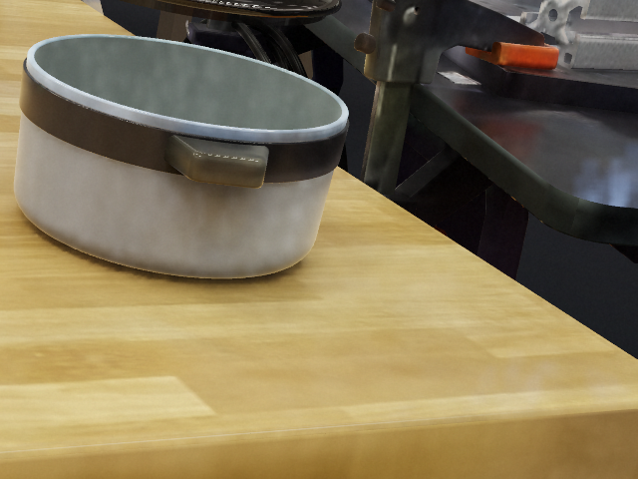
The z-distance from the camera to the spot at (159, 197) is 601 mm.
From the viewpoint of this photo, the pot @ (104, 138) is 597 mm away.
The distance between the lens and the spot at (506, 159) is 735 mm.
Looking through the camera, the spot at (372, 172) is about 827 mm away.
